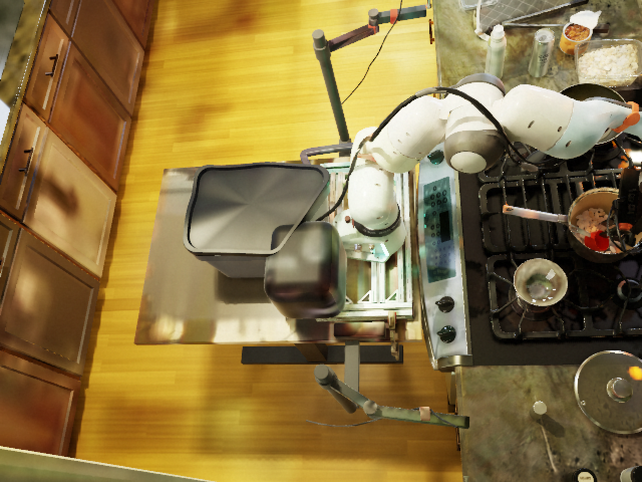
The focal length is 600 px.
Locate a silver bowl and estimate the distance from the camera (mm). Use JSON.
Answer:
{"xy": [534, 275], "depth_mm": 1504}

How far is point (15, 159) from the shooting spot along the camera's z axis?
221.6cm

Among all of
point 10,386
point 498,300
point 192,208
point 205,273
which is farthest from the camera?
point 10,386

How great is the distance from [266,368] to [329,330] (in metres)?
0.920

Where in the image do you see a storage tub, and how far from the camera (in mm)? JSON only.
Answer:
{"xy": [236, 269], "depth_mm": 1753}

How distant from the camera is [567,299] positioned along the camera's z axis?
5.010 feet

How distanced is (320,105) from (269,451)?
168.5cm

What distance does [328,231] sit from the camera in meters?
1.588

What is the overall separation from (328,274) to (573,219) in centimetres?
64.3

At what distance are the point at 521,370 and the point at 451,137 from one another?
65.4cm

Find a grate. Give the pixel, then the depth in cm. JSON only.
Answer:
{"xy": [575, 181], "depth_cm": 162.6}

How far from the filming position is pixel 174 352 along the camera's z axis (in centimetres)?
265.7

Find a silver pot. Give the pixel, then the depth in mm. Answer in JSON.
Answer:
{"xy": [598, 198], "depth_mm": 1511}

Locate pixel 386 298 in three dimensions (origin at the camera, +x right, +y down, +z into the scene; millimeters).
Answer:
(189, 166, 1724)

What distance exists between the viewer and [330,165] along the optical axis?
190.1 centimetres

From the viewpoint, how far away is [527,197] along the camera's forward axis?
5.459ft

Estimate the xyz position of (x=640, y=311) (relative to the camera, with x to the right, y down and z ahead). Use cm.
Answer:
(78.8, 17.4, 148.0)

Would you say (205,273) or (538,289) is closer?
(538,289)

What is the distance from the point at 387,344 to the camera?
8.191 feet

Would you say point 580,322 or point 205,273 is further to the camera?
point 205,273

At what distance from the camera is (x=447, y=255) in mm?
1652
